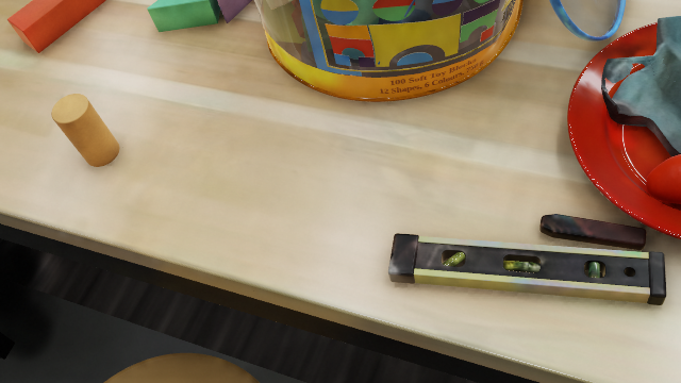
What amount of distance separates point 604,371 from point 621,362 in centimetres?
1.6

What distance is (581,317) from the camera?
1.978 feet

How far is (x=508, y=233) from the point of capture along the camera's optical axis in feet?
2.15

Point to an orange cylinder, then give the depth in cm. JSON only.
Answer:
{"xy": [85, 132], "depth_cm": 73.7}

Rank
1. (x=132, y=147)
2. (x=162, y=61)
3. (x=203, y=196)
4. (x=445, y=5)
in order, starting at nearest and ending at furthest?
(x=445, y=5) < (x=203, y=196) < (x=132, y=147) < (x=162, y=61)

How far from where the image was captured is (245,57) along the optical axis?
2.733 feet

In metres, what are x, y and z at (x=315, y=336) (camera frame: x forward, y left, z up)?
(1.758, 0.059, -0.343)

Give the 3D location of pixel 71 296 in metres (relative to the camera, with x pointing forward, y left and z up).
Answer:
(1.956, 0.705, -0.275)

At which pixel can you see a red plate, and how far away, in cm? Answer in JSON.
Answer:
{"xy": [603, 138], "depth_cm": 66.8}

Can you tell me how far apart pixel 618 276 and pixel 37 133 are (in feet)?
2.02

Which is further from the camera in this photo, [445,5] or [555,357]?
[445,5]

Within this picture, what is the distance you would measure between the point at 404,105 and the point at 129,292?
4.488ft

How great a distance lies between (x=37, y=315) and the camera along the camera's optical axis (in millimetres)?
1942

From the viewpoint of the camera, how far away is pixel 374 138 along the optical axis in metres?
0.74

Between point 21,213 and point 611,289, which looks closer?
point 611,289

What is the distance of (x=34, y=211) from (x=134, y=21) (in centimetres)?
27.1

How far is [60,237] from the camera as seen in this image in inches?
30.19

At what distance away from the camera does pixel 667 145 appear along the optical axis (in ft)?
2.15

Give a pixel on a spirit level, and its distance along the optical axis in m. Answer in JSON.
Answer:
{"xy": [484, 260], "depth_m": 0.627}

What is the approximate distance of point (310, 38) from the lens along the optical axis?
0.71 metres

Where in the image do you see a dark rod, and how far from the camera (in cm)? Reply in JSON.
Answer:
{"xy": [611, 233], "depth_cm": 62.7}
